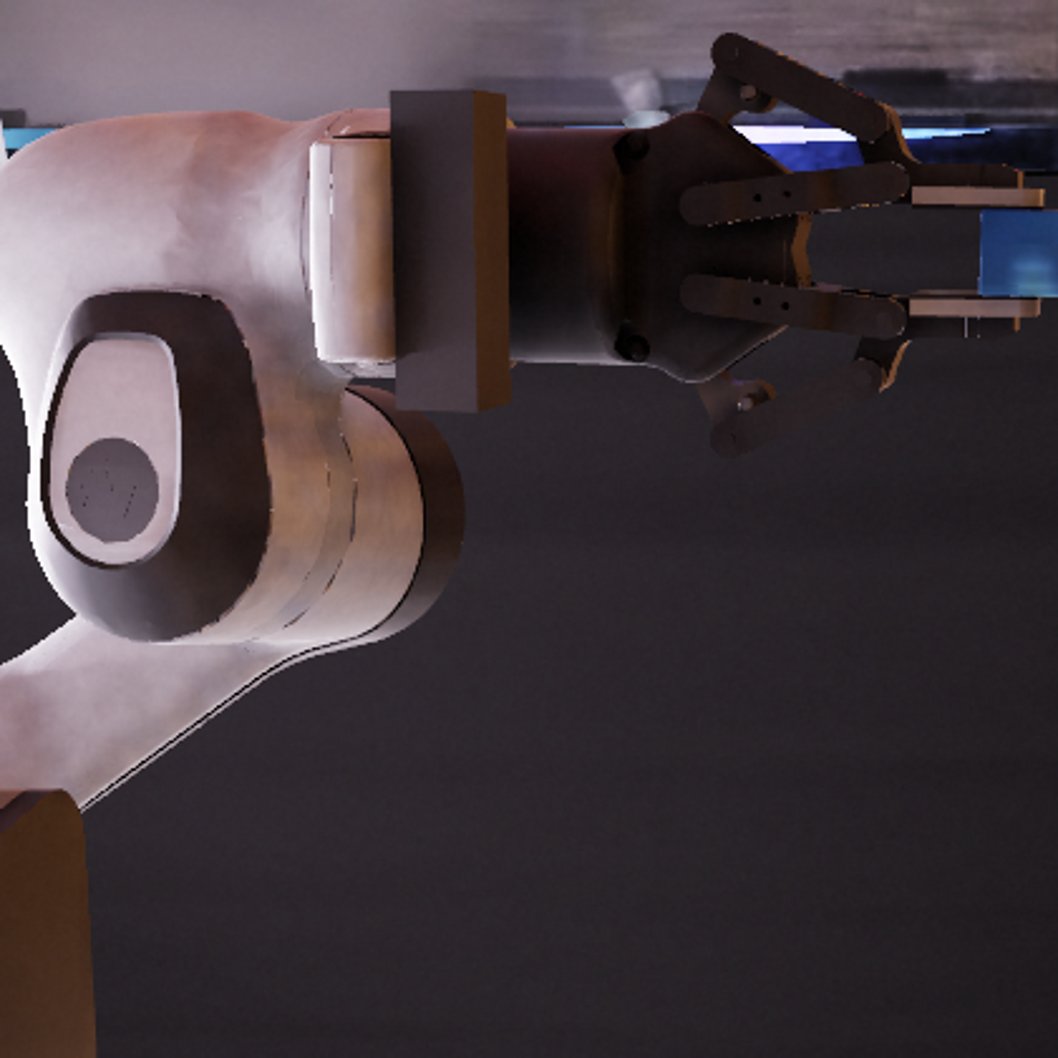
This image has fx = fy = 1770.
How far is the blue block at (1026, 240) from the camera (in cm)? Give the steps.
True span ~ 2.5 cm
Endpoints: (1026, 209), (1026, 296)
Span in pixels = 296 - 209 = 87 px
Depth = focal length * true span / span in pixels = 1770 * 2.5 / 87 = 50.9 cm
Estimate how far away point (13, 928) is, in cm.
9.3
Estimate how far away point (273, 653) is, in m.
0.673
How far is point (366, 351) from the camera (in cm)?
50.0
